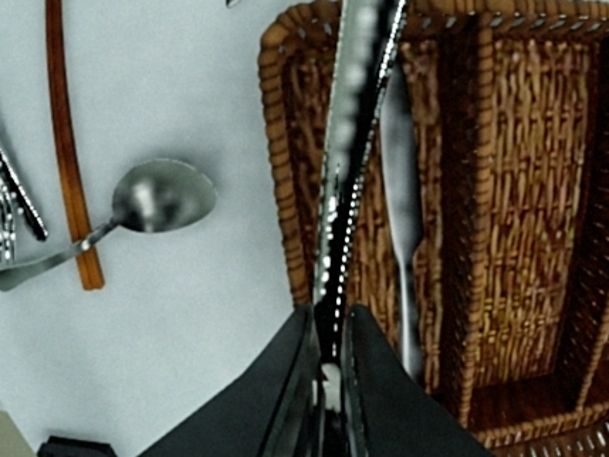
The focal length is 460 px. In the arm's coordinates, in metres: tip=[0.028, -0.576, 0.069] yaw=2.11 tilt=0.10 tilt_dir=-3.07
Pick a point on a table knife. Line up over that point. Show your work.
Table knife: pixel (410, 196)
Going straight down, the gripper lands at: (325, 158)
Error right in the image ≈ 0.042 m
Error up in the image ≈ -0.019 m
Image right, in the arm's axes = (cos(yaw), sin(yaw)) = (cos(2.11), sin(2.11)) = (-0.513, 0.858)
Image up, in the arm's axes = (-sin(yaw), cos(yaw)) = (-0.858, -0.513)
Move = error right × image right + error up × image up = 0.042 × (-0.513, 0.858) + (-0.019) × (-0.858, -0.513) = (-0.005, 0.046) m
Target = tip + move = (0.028, -0.576) + (-0.005, 0.046) = (0.023, -0.530) m
Length of the move = √((-0.005)² + 0.046²) = 0.046 m
Lined up before the move (within 0.02 m)? 0.046 ≥ 0.02, so no
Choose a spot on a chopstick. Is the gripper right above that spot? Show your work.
Chopstick: pixel (60, 77)
Going straight down, the gripper lands at: (325, 158)
Error right in the image ≈ -0.133 m
Error up in the image ≈ 0.050 m
Image right, in the arm's axes = (cos(yaw), sin(yaw)) = (cos(2.11), sin(2.11)) = (-0.513, 0.858)
Image up, in the arm's axes = (-sin(yaw), cos(yaw)) = (-0.858, -0.513)
Move = error right × image right + error up × image up = -0.133 × (-0.513, 0.858) + 0.050 × (-0.858, -0.513) = (0.025, -0.140) m
Target = tip + move = (0.028, -0.576) + (0.025, -0.140) = (0.053, -0.716) m
Length of the move = √(0.025² + (-0.140)²) = 0.142 m
Lined up (within 0.02 m)? 0.142 ≥ 0.02, so no
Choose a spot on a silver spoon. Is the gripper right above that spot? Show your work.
Silver spoon: pixel (158, 200)
Going straight down, the gripper lands at: (325, 158)
Error right in the image ≈ -0.088 m
Error up in the image ≈ -0.021 m
Image right, in the arm's axes = (cos(yaw), sin(yaw)) = (cos(2.11), sin(2.11)) = (-0.513, 0.858)
Image up, in the arm's axes = (-sin(yaw), cos(yaw)) = (-0.858, -0.513)
Move = error right × image right + error up × image up = -0.088 × (-0.513, 0.858) + (-0.021) × (-0.858, -0.513) = (0.063, -0.065) m
Target = tip + move = (0.028, -0.576) + (0.063, -0.065) = (0.091, -0.641) m
Length of the move = √(0.063² + (-0.065)²) = 0.091 m
Lined up (within 0.02 m)? 0.091 ≥ 0.02, so no
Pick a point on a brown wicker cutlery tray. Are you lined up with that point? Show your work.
Brown wicker cutlery tray: pixel (588, 186)
Going straight down, the gripper lands at: (325, 158)
Error right in the image ≈ 0.145 m
Error up in the image ≈ -0.017 m
Image right, in the arm's axes = (cos(yaw), sin(yaw)) = (cos(2.11), sin(2.11)) = (-0.513, 0.858)
Image up, in the arm's axes = (-sin(yaw), cos(yaw)) = (-0.858, -0.513)
Move = error right × image right + error up × image up = 0.145 × (-0.513, 0.858) + (-0.017) × (-0.858, -0.513) = (-0.060, 0.133) m
Target = tip + move = (0.028, -0.576) + (-0.060, 0.133) = (-0.032, -0.443) m
Length of the move = √((-0.060)² + 0.133²) = 0.146 m
Lined up (within 0.02 m)? 0.146 ≥ 0.02, so no
